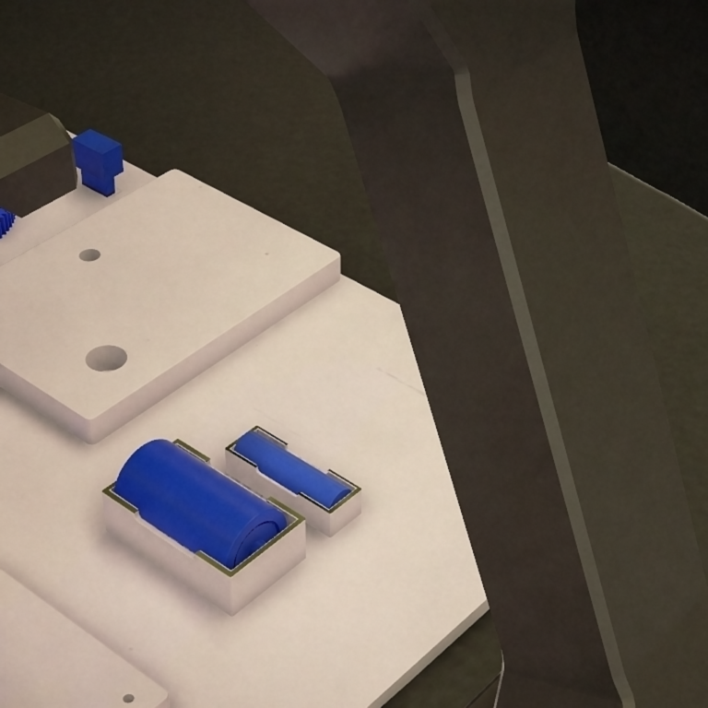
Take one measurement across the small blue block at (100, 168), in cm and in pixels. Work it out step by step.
Real span ~ 3.1 cm
Endpoints: (95, 132), (104, 196)
Apparent span = sqrt((104 - 95)**2 + (196 - 132)**2) = 65 px
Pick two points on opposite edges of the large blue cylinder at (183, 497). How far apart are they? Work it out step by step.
Real span ~ 6.1 cm
Endpoints: (126, 461), (261, 547)
Apparent span = sqrt((261 - 126)**2 + (547 - 461)**2) = 160 px
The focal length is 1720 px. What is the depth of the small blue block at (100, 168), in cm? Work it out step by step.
Distance from the camera = focal length * real span / apparent span = 1720 * 3.1 / 65 = 82.0 cm
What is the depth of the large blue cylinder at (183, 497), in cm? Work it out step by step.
Distance from the camera = focal length * real span / apparent span = 1720 * 6.1 / 160 = 65.6 cm
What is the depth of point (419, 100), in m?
0.328
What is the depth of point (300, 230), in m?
0.812
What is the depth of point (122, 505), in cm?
62.6
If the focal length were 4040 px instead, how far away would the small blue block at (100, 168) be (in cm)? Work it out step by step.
Distance from the camera = focal length * real span / apparent span = 4040 * 3.1 / 65 = 192.7 cm
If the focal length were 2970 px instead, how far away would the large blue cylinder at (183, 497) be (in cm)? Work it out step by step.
Distance from the camera = focal length * real span / apparent span = 2970 * 6.1 / 160 = 113.2 cm
